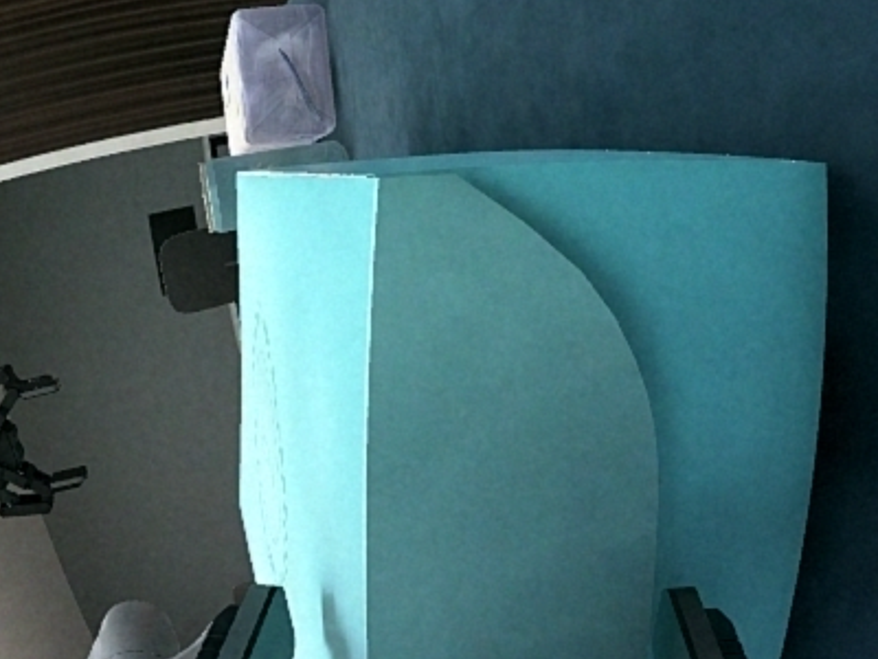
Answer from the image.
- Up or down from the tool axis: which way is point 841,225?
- Up.
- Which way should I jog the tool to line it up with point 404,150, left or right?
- Left.
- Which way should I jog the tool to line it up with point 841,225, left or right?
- Right.
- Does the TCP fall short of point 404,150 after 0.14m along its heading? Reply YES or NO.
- YES.
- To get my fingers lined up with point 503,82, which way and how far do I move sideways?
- 0.010m right.
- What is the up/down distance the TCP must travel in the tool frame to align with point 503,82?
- 0.121m up.
